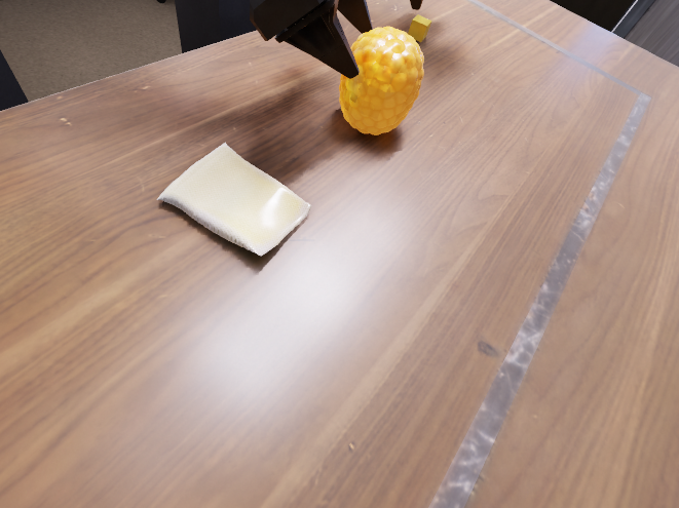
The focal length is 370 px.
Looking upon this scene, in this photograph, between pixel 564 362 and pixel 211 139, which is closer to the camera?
pixel 564 362

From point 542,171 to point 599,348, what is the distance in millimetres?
219

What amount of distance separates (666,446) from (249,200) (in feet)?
1.229

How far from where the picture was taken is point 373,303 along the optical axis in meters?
0.295

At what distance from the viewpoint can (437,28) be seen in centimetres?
60.2

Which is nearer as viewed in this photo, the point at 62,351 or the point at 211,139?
the point at 62,351

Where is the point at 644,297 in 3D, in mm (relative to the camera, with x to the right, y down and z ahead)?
(297, 42, 361)

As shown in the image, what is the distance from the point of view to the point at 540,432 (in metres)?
0.266

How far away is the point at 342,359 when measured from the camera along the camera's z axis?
26.5 centimetres

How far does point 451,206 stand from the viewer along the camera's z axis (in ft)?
1.230

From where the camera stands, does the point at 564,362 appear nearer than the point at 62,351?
No

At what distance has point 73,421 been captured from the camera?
21.2cm

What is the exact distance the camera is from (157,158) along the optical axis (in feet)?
1.082

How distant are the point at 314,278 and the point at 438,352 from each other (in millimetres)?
111

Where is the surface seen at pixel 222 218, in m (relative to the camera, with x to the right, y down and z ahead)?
(-0.094, -0.029, 0.292)

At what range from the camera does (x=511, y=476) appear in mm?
246

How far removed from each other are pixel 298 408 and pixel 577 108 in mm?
586
